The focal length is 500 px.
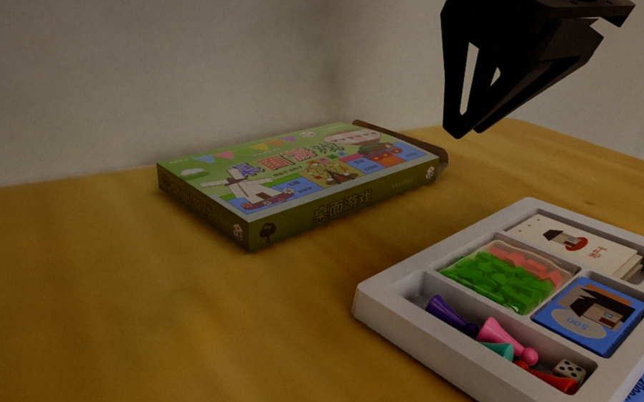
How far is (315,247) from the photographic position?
0.309 metres

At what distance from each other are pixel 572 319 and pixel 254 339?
147 mm

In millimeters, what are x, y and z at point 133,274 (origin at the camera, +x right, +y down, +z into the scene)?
(-104, 40, 273)

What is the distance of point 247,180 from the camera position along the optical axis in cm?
34.1

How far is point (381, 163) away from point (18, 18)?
0.895ft

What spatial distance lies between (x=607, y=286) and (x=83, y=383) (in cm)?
25.8

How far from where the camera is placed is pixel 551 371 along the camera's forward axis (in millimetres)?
216

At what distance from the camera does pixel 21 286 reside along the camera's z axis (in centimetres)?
25.7

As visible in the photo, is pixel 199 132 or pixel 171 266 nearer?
pixel 171 266

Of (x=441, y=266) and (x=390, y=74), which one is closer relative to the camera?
(x=441, y=266)

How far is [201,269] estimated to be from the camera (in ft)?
0.922

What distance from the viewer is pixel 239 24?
16.52 inches

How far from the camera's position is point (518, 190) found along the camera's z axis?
0.409 m

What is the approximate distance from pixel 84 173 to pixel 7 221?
0.299ft

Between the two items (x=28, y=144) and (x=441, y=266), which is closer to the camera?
(x=441, y=266)

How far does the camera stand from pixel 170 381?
0.672ft

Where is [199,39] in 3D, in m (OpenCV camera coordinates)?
(-0.100, -0.132, 0.407)
